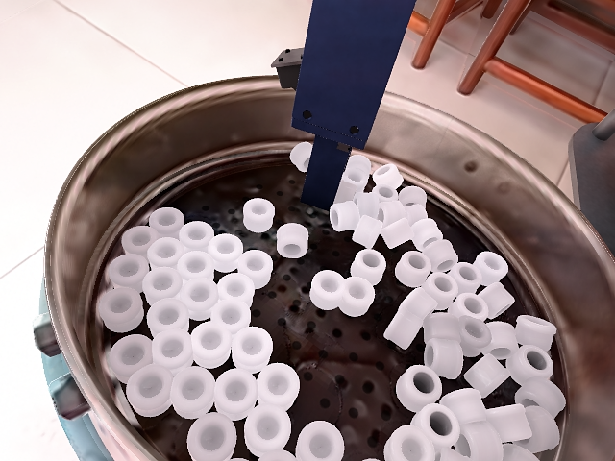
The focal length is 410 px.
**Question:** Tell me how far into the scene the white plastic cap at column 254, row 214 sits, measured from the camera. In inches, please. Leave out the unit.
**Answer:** 12.2

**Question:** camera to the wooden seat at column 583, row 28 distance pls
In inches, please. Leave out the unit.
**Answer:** 41.3

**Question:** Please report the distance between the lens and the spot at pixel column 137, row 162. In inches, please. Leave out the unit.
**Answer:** 11.2

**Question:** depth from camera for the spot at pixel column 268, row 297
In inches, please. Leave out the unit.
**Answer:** 11.1

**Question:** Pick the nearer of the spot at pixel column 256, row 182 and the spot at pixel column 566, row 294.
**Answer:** spot at pixel column 566, row 294

